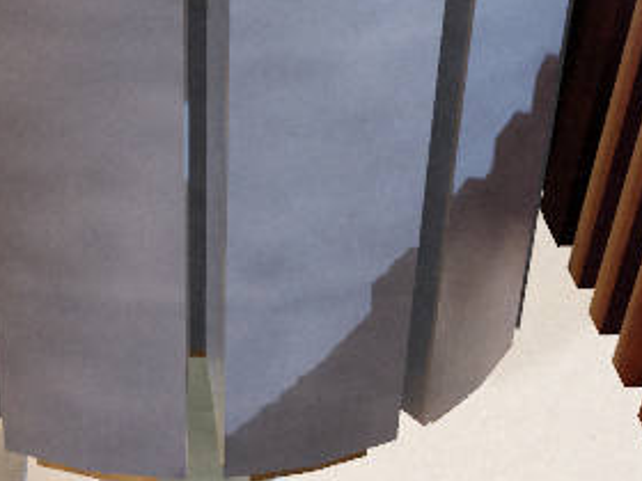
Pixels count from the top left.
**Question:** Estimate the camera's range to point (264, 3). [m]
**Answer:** 0.044 m

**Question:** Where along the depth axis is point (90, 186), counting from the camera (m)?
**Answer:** 0.048 m

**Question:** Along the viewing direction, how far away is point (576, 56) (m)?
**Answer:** 0.066 m

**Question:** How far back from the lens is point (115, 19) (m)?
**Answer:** 0.044 m

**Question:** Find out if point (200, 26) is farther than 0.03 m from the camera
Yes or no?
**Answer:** yes

